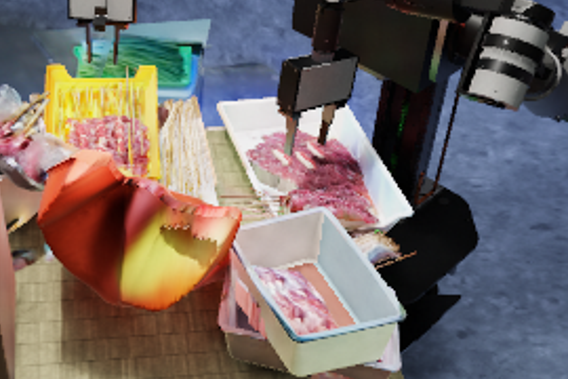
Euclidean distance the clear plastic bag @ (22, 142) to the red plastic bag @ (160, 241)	1.4 ft
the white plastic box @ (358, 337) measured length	0.9 ft
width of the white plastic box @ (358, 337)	0.6 ft
